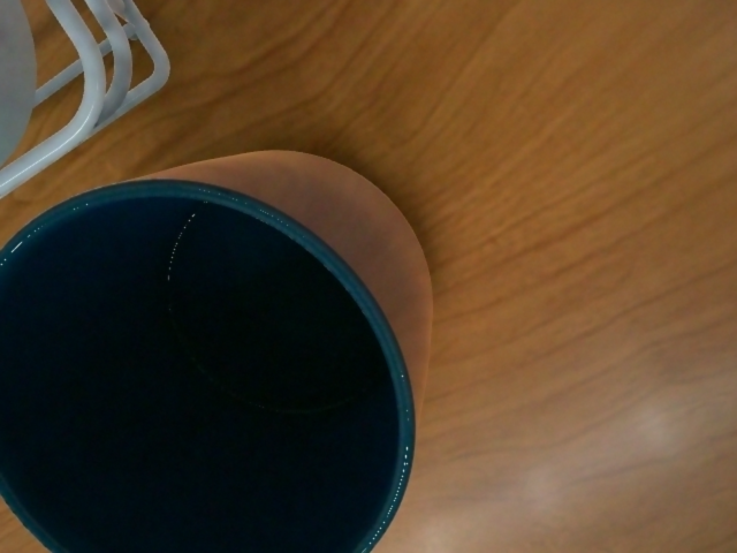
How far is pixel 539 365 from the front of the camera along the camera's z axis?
8.80 inches

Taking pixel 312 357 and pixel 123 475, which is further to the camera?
pixel 312 357

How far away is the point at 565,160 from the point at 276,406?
0.356 feet

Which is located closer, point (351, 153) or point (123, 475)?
point (123, 475)

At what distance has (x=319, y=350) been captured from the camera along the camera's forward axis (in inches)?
8.88

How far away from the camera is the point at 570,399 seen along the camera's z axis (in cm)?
22.5

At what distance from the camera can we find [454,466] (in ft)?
0.773

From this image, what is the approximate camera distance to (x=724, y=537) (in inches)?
8.99

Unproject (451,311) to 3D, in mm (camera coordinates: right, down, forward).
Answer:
(24, 10, 223)

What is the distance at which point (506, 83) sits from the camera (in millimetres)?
205

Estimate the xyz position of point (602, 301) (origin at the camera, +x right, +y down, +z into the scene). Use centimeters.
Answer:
(6.5, 0.7, 21.6)

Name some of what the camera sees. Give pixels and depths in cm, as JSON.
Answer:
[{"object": "white wire dish rack", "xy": [88, 122], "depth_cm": 14.0}]

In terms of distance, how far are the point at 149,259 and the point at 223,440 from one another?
0.053m

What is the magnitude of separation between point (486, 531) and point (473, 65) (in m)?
0.139

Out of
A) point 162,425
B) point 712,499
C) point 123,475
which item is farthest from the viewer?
point 712,499

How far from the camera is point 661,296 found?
0.699ft

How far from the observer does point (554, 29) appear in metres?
0.200

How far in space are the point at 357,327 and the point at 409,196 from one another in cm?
4.0
